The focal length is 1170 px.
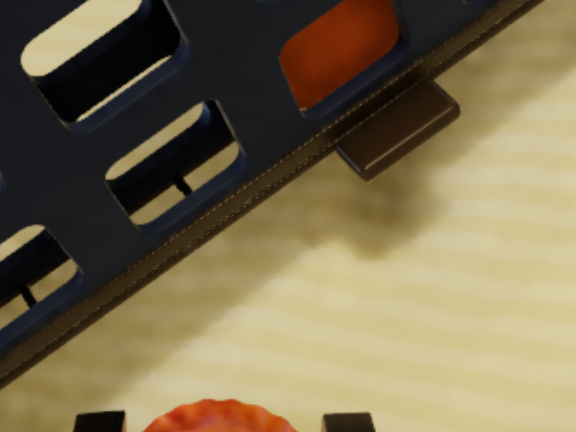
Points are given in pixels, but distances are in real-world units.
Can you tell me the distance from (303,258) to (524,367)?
0.160ft

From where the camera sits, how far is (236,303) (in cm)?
24.0

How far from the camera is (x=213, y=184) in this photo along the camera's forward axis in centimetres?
20.7

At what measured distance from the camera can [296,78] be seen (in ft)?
0.680

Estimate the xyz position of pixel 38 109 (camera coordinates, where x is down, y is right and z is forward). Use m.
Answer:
(-0.016, -0.037, 0.168)

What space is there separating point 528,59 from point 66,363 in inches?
4.72

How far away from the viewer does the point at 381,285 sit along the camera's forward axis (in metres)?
0.234

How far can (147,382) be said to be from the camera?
0.777 ft

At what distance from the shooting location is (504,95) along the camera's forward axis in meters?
0.257

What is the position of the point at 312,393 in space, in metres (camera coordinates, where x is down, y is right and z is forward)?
(0.034, 0.004, 0.223)

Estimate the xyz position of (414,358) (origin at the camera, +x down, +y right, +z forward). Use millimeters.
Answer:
(27, 23, 224)

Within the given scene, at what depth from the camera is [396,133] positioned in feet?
0.690

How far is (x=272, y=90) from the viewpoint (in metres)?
0.196

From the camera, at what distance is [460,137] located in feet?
0.837
